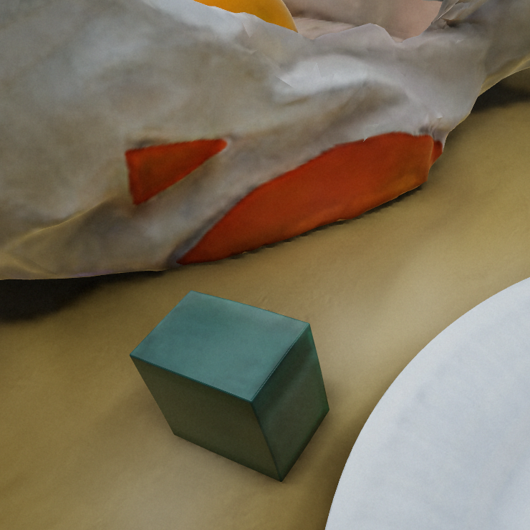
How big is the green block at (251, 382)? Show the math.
Actual span: about 5.5 cm
Edge pixels: (146, 336), (325, 416)
Apparent span = sqrt((325 - 146)^2 + (416 - 336)^2) = 196 px
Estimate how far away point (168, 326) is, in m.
0.149
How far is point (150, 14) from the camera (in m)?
0.150
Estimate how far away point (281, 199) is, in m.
0.223
